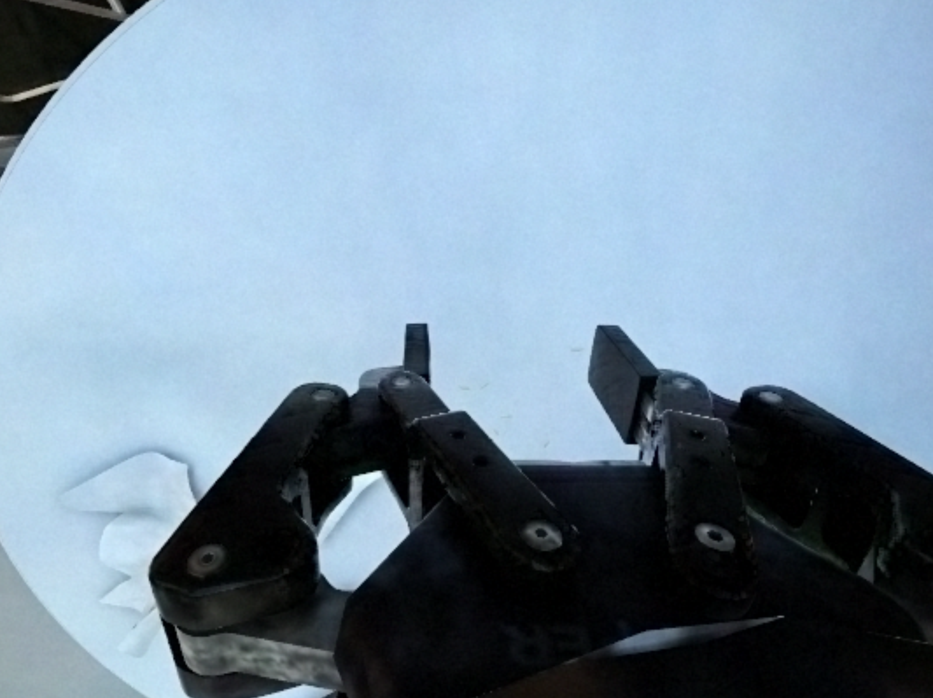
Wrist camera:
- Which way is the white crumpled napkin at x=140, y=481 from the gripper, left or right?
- Left
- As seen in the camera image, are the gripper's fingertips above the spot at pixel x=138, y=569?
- Yes
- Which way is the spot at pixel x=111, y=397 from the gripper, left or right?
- Left
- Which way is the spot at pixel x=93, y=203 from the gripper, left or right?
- Left
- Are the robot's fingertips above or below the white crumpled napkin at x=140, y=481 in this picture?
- Above
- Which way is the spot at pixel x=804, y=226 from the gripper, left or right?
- Right
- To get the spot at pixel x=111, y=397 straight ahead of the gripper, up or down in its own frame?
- Down
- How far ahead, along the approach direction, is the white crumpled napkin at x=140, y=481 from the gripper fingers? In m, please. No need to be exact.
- 0.12 m
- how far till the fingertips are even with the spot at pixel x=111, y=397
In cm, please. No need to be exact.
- 13 cm
